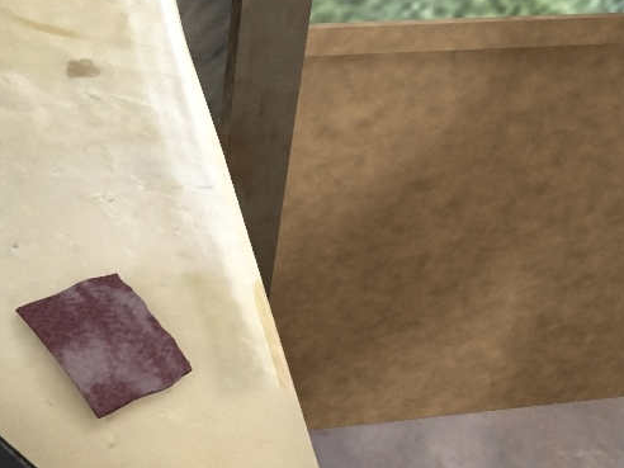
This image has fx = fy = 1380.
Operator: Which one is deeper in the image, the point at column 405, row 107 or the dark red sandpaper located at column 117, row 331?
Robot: My answer is the point at column 405, row 107.
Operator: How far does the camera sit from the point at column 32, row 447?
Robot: Around 0.48 meters.
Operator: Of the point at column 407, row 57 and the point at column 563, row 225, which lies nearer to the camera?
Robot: Should be the point at column 407, row 57.
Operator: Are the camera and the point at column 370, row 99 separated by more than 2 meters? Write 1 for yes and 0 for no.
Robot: 0
